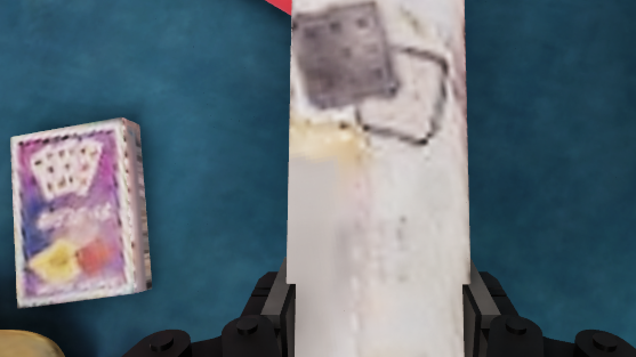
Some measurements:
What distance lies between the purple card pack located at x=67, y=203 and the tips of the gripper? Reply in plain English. approx 0.184 m
